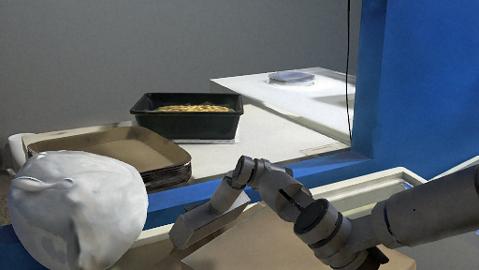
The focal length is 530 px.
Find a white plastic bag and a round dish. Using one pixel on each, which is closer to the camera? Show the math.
White plastic bag: pixel (54, 195), depth: about 104.9 cm
Round dish: pixel (297, 77), depth: about 287.6 cm
Compare the depths: 104.9 < 287.6
Closer: white plastic bag
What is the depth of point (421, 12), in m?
1.56
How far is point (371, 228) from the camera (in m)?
0.67
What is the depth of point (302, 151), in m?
1.72
